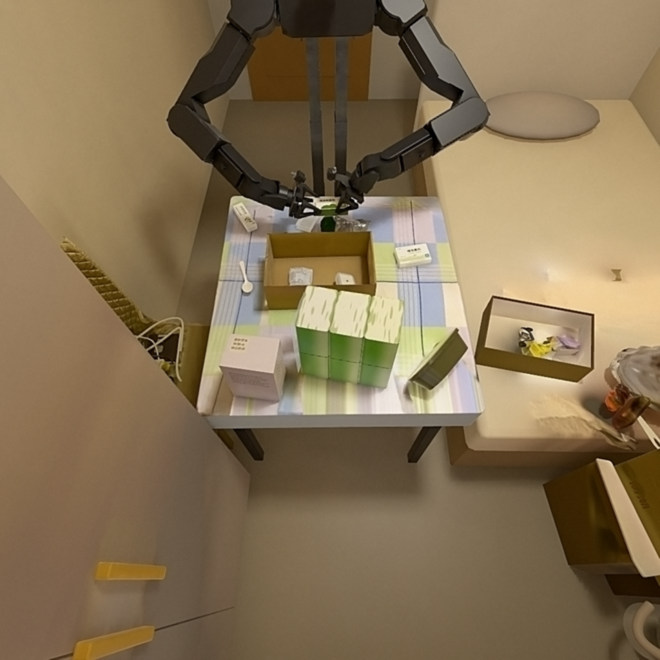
Input: Could you check if point column 287, row 204 is closer to the camera than 2 metres?
1. No 2. Yes
Output: 2.
Input: Is the pale cube-shaped carton at pixel column 249, row 365 nearer the camera than point column 320, row 110 is?
1. No 2. Yes
Output: 2.
Input: How far does point column 276, row 397 lie from the point of view of this shot?
1. 2.73 metres 2. 1.77 metres 3. 1.14 metres
Output: 3.
Input: Going by depth from the camera, is the white tablet carton at pixel column 422, row 252 the nearer one relative to the green tissue multipack at pixel column 341, row 321?
1. No 2. Yes
Output: 1.
